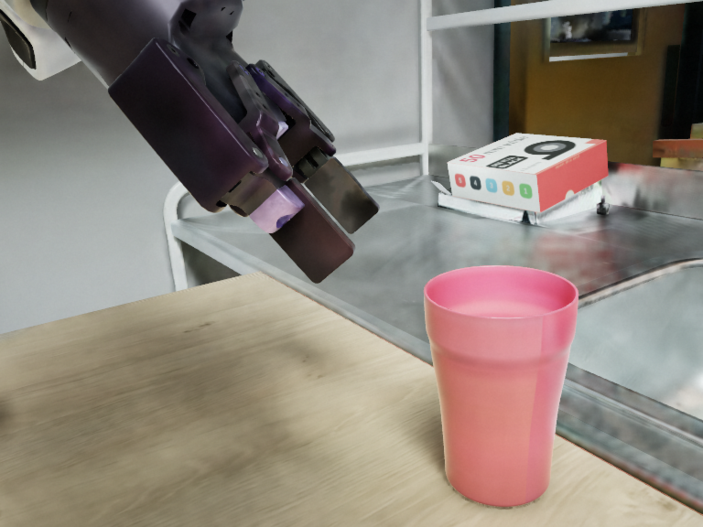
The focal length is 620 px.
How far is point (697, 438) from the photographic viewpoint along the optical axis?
36.4 centimetres

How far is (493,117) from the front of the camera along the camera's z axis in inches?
54.28

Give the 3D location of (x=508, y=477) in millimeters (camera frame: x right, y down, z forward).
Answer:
(76, 104, 303)

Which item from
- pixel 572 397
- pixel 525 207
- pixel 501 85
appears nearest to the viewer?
pixel 572 397

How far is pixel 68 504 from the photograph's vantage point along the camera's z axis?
335mm

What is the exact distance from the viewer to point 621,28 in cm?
174.3

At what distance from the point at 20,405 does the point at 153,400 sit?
9.6 centimetres

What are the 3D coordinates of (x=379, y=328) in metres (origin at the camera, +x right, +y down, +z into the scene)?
(0.025, 0.058, 0.546)

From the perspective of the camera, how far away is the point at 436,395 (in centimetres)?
42.0

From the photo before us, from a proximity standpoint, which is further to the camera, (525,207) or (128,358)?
(525,207)

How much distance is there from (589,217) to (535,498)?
2.086ft

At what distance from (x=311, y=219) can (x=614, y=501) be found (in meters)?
0.21

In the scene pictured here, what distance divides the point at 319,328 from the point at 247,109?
1.034ft

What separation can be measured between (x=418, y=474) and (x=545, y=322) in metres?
0.12

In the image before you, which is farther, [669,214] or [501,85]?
[501,85]

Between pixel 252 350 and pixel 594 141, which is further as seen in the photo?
pixel 594 141

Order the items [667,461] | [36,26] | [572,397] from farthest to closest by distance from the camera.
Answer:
[572,397] → [667,461] → [36,26]

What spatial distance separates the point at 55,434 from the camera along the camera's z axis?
40.3cm

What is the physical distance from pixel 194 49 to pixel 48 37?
0.10 m

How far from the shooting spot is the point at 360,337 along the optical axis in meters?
0.52

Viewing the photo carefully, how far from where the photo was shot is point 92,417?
16.54 inches

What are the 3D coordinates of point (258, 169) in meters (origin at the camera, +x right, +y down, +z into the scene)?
(-0.032, -0.033, 0.216)

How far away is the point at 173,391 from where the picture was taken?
1.472ft
